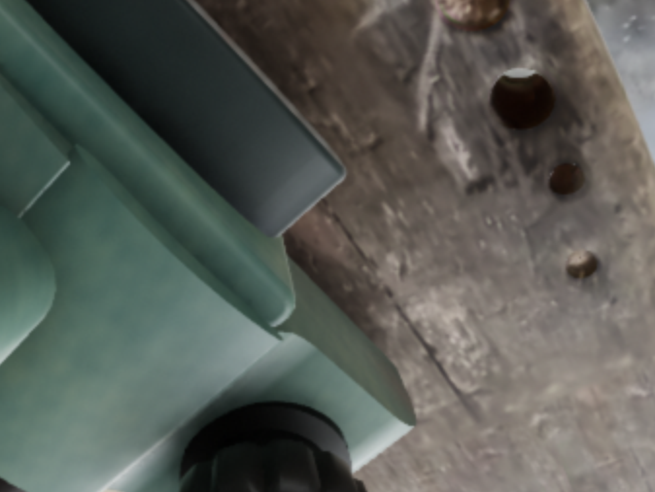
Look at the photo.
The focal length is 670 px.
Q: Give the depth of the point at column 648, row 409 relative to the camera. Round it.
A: 24 centimetres
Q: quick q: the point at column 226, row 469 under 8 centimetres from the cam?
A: no
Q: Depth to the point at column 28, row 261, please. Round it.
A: 12 centimetres
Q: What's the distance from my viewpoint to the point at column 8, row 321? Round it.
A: 11 centimetres
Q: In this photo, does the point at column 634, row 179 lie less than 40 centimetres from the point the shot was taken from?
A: yes
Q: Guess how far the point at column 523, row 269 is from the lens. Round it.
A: 23 centimetres
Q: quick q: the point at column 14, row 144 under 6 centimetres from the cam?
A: no
